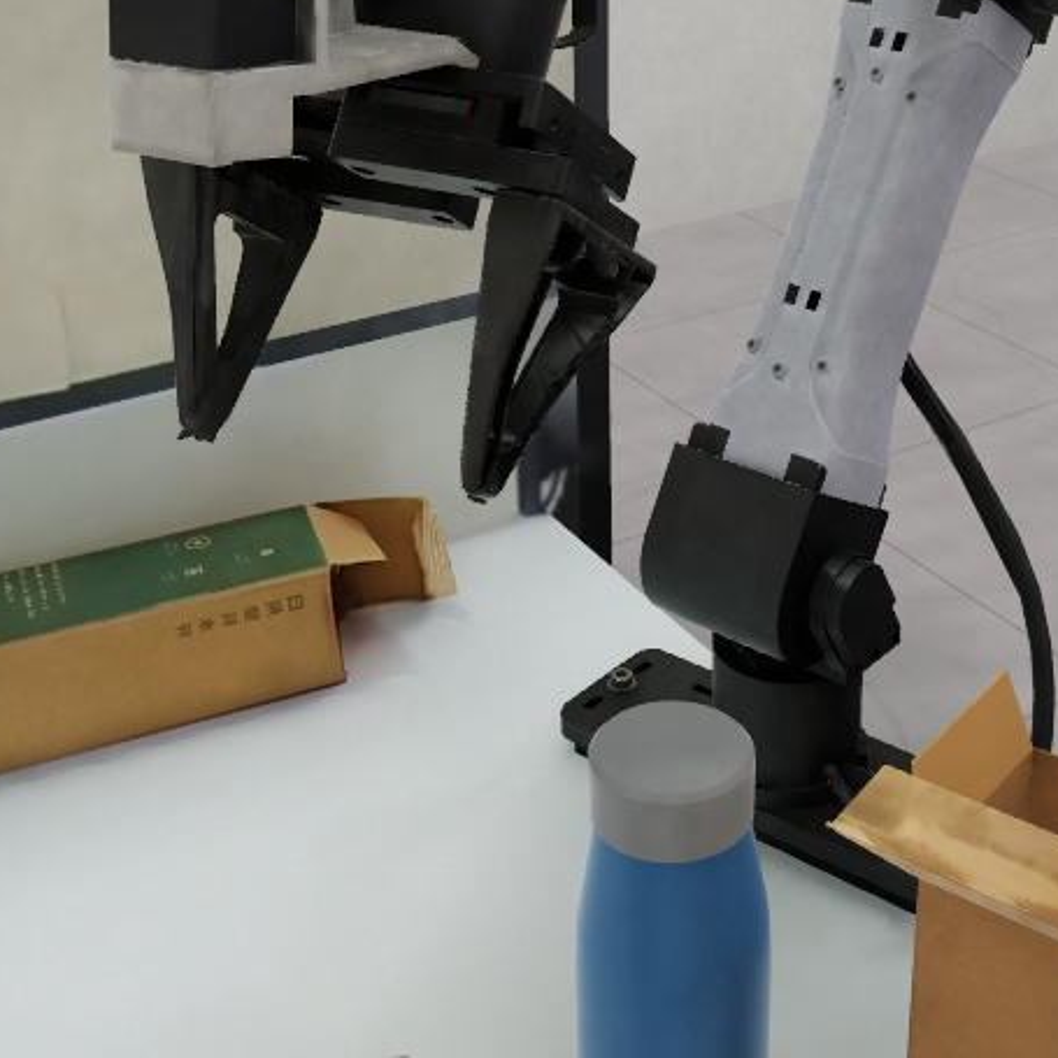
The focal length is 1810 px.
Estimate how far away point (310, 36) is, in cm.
40.1
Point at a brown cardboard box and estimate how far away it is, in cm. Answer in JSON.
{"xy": [1042, 842], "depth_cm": 35.0}
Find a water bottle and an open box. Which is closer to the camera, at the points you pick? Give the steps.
Water bottle: pixel (677, 928), depth: about 47.0 cm
Open box: pixel (184, 638), depth: about 79.5 cm
Depths: 47.0 < 79.5
Closer: water bottle
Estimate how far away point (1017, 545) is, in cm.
71.1
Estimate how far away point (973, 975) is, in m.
0.419
